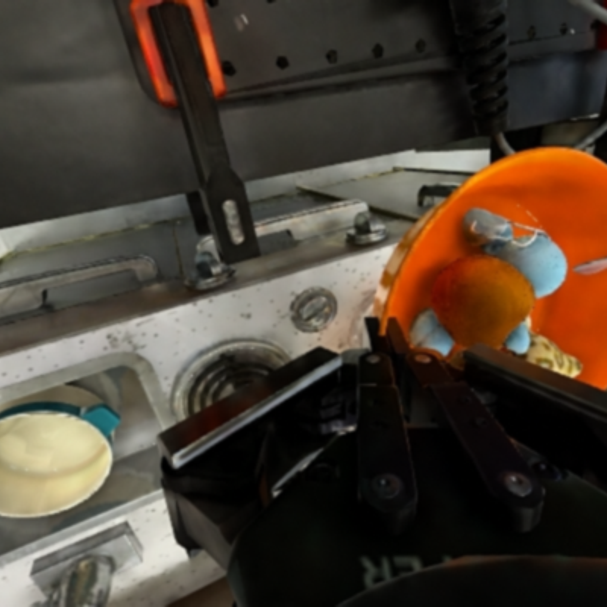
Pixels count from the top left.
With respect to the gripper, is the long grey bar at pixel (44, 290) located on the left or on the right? I'd say left.
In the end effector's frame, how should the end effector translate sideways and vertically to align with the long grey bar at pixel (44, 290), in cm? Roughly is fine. The gripper should go 35 centimeters left and 7 centimeters down.
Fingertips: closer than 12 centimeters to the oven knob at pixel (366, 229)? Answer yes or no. no
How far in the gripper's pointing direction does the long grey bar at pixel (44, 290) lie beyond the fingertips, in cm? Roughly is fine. About 25 centimeters, forward only.
